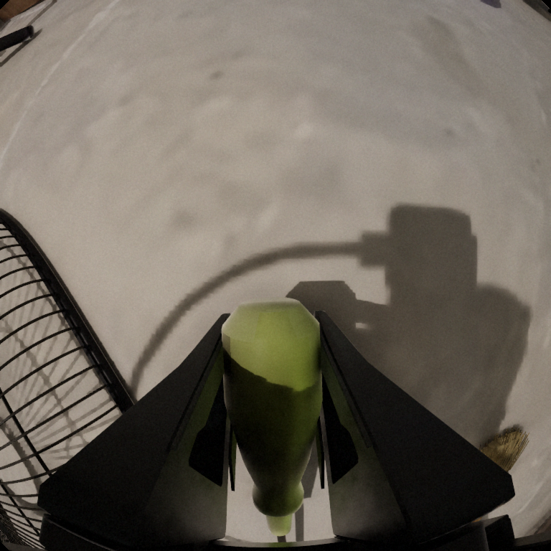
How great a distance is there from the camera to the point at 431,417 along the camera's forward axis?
0.128ft

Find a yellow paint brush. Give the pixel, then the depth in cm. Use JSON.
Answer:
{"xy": [509, 443], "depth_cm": 10.4}

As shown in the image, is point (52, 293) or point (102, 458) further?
point (52, 293)

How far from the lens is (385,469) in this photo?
0.031 m

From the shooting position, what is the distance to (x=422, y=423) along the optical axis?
38mm

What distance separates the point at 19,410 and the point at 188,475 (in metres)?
0.106

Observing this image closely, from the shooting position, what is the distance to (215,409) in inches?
3.11

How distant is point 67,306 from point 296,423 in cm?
13.3

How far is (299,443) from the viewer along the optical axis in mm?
70

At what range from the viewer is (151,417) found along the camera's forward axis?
0.043 m

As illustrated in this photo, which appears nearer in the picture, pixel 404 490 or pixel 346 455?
pixel 404 490

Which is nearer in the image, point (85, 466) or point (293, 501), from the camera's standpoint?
point (85, 466)

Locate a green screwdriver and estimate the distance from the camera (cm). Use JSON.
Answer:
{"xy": [286, 412], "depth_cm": 6.5}

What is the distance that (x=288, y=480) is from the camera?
0.243ft

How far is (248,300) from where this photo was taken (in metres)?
0.081

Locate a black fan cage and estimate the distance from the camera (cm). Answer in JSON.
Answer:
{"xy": [85, 334], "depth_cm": 11.5}

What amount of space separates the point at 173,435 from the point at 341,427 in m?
0.057

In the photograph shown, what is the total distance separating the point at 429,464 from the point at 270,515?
0.090 metres

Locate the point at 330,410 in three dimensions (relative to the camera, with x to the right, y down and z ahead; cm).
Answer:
(1.8, 4.4, 7.8)

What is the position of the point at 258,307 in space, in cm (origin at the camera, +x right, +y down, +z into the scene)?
(-0.5, 0.9, 7.3)
